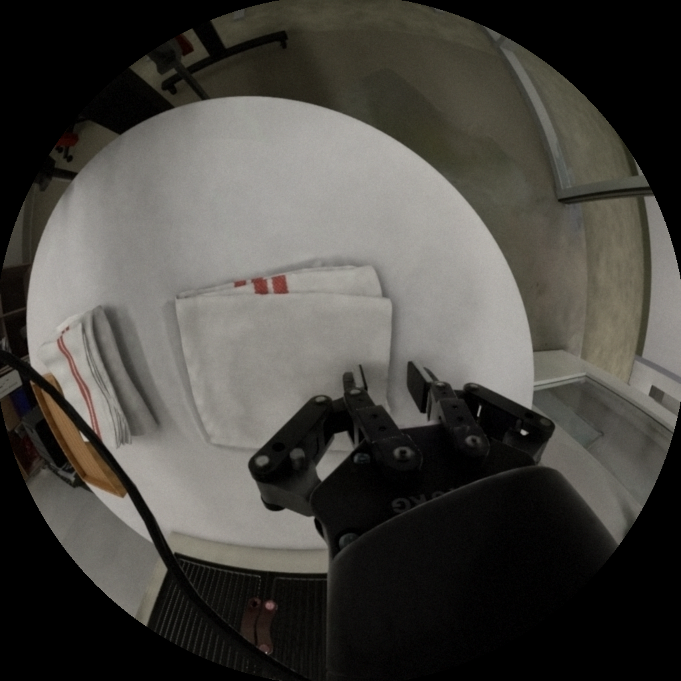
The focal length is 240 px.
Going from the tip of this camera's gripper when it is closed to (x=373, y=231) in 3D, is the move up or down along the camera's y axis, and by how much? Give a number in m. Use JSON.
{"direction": "up", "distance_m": 0.104}

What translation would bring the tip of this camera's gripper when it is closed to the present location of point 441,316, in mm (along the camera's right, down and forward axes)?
(49, -45, 9)

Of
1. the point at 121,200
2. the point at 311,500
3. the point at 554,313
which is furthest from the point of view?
the point at 554,313

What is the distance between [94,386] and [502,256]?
42.1cm

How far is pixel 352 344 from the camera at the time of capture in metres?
0.17

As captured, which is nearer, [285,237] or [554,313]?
[285,237]

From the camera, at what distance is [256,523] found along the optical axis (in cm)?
25.3

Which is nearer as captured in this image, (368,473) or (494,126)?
(368,473)

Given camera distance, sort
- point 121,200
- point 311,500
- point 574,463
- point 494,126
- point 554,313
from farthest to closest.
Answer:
point 554,313 → point 494,126 → point 574,463 → point 121,200 → point 311,500

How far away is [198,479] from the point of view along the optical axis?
0.743 feet

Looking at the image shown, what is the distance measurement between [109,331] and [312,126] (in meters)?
0.26

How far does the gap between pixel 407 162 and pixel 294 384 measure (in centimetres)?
19.6

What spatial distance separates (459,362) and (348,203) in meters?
0.16

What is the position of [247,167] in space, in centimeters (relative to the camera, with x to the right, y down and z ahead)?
(-7.2, -13.3, 14.0)

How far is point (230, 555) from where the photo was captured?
25.5 cm

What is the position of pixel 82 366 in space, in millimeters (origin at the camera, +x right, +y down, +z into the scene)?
(-278, 28, 147)

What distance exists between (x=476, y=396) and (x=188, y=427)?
0.838ft

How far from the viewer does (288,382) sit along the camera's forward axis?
0.594 ft

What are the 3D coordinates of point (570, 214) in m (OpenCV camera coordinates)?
(1.330, -0.730, 0.774)

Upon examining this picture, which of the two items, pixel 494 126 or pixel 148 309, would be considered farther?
pixel 494 126

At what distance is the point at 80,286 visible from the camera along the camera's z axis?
5.99 inches

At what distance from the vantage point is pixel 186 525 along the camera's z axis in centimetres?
26.8

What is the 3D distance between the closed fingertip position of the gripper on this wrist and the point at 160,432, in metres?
0.25

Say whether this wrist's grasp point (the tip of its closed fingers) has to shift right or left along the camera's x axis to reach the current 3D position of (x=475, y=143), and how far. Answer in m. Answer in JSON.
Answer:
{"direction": "right", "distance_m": 0.587}

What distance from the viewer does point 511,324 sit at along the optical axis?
18.2 cm

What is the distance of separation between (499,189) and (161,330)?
4.161ft

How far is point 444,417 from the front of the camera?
0.09 m
